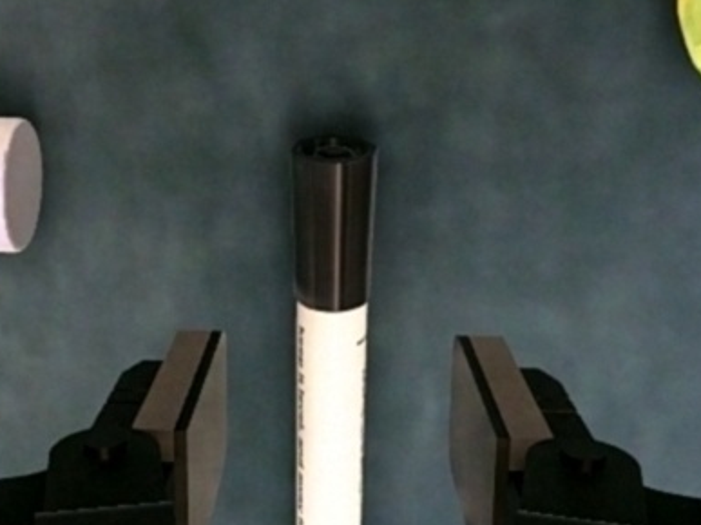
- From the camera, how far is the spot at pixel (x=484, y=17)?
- Its depth is about 18.9 centimetres.
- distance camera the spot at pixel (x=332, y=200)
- Roughly 18.7 centimetres.
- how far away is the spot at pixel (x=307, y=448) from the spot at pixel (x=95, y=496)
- Straight line: 11.2 centimetres.
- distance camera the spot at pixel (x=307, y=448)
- About 21.2 centimetres from the camera.
